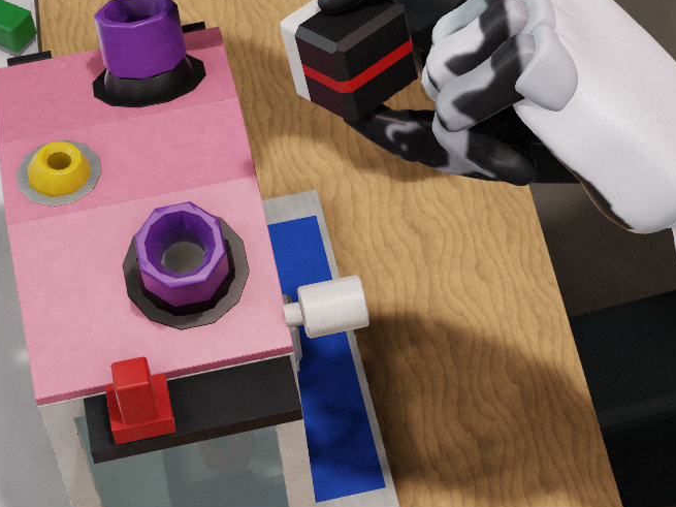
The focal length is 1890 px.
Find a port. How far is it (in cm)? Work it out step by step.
Pixel: (187, 248)
Opposite edges: (171, 204), (191, 303)
Size in the image = √((191 - 171)² + (303 - 204)²) = 101 px
Actual size ≈ 4.1 cm
Distance = focal length · actual size / size in the image = 1890 · 4.1 / 101 = 76.7 cm
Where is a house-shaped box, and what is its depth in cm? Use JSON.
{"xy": [214, 471], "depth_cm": 81.8}
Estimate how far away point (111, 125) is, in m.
0.803
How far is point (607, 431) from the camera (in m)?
1.120
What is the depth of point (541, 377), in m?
0.924
